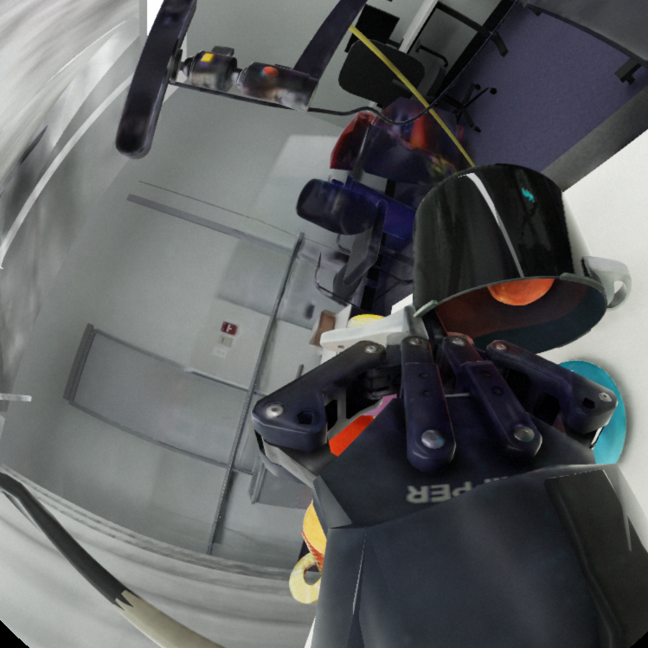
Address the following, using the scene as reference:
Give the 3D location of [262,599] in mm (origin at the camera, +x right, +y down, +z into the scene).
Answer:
(-318, 1429, 1197)

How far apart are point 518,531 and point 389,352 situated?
0.10 m

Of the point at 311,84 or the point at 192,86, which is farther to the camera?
the point at 192,86

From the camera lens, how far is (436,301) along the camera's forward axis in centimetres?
13.5

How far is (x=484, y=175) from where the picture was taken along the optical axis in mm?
135

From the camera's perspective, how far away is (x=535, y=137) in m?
1.24

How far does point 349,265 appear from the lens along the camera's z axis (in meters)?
1.96

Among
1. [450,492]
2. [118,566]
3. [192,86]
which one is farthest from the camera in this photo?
[118,566]

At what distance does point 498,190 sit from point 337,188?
1699 mm

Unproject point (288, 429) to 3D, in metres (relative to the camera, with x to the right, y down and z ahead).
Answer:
(-0.010, 0.029, 0.085)

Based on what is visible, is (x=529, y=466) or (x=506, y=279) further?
(x=506, y=279)

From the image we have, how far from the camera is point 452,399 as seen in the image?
0.10 meters

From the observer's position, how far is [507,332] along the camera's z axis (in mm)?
203

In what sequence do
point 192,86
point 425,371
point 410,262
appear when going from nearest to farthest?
1. point 425,371
2. point 192,86
3. point 410,262

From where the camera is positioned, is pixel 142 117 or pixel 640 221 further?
pixel 142 117

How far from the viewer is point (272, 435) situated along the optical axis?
0.09m

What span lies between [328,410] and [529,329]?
16.5cm

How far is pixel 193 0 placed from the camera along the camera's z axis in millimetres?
152

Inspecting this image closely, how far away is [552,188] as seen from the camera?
12.6cm

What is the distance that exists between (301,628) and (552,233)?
174.8 cm

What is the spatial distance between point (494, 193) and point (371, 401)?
112 millimetres

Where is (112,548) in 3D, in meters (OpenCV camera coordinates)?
(-1.130, 1.244, 1.156)
